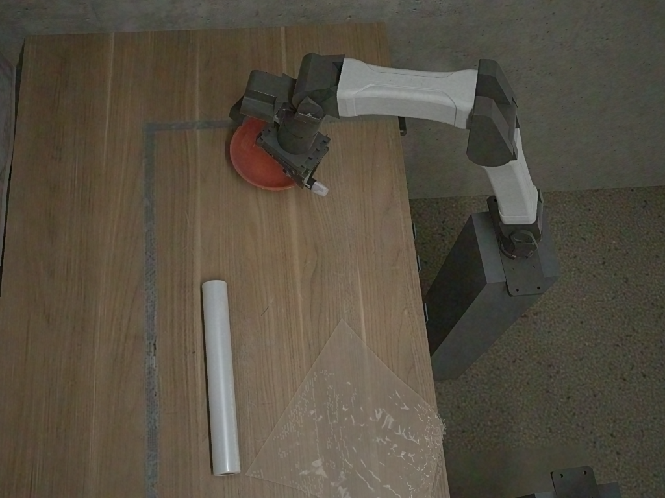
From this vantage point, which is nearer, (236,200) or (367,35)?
(236,200)

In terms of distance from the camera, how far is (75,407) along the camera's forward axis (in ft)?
3.789

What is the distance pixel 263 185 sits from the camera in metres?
1.314

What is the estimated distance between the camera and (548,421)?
6.734 ft

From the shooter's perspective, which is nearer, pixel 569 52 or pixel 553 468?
pixel 569 52

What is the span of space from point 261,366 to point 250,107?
0.435 metres

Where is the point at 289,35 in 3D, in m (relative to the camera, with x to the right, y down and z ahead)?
(-0.087, -0.436, 1.467)

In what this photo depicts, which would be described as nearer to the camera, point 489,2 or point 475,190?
point 489,2

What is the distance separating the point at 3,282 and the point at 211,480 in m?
0.493

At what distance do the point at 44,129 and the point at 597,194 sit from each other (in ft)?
5.682

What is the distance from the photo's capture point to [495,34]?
156.5cm

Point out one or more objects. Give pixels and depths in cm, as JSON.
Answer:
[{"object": "clear plastic sheet", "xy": [326, 452], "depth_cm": 115.0}]

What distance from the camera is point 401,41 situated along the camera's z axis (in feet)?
5.115

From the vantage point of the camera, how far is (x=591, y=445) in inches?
80.09

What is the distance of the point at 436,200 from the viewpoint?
2308mm

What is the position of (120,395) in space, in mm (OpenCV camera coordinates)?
(-345, 239, 1166)

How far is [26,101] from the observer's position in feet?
4.492

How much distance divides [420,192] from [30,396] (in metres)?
1.408
